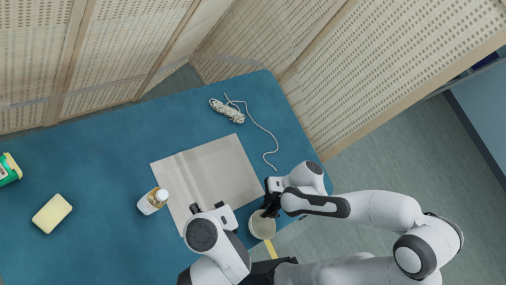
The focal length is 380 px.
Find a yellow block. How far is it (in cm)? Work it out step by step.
Pixel: (46, 214)
Edges: (44, 206), (60, 222)
Size in pixels = √((60 - 44)² + (222 - 206)²) = 23 px
True size ≈ 7.2 cm
Depth = focal length × true size / size in pixels = 380 × 7.2 / 23 = 119.0 cm
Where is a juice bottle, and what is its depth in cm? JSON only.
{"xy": [145, 206], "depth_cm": 131.0}
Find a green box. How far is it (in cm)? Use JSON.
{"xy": [0, 165], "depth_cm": 117.4}
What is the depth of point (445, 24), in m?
1.291
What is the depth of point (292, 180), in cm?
135.9
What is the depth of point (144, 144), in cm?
148.5
